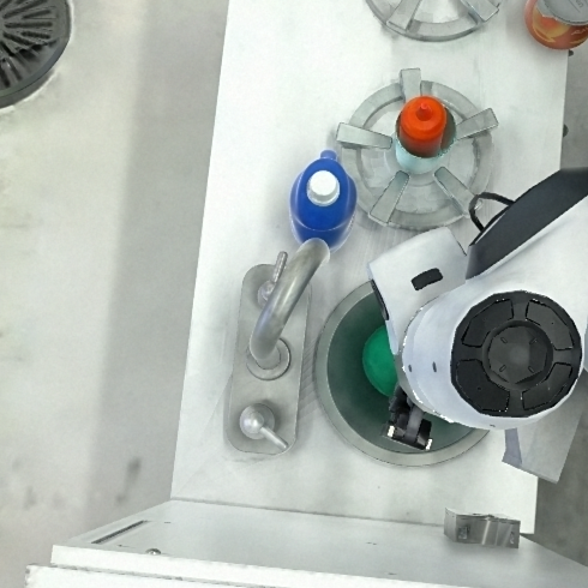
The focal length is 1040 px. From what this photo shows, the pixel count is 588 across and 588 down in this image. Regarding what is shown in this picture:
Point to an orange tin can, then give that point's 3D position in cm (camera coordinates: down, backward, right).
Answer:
(543,25), at (-22.8, -87.4, 21.1)

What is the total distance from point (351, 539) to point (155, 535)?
148mm

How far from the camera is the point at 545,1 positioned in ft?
2.830

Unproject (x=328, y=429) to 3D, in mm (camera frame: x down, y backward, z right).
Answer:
(113, -865, 29)

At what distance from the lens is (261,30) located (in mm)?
914

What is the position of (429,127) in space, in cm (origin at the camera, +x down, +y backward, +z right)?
(-12.6, -78.5, 10.3)

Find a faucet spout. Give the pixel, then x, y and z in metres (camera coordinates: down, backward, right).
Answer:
(265, 328), at (0.024, -0.722, -0.020)

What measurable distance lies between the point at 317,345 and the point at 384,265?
190 millimetres

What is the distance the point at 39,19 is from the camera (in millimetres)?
1393

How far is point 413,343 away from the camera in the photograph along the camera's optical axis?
2.153 feet

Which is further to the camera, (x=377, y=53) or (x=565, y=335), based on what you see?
(x=377, y=53)

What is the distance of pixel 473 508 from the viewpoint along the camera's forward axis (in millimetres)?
853

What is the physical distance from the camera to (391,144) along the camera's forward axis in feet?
2.874

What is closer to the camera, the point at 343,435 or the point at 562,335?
the point at 562,335

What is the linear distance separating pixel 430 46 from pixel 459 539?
0.433 metres

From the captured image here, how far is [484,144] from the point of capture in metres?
0.882

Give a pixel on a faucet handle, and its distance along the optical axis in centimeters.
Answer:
(263, 423), 80.6 centimeters

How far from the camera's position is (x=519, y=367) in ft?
1.794

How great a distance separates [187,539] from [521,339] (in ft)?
0.688

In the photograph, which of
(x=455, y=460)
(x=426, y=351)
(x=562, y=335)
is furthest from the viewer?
(x=455, y=460)
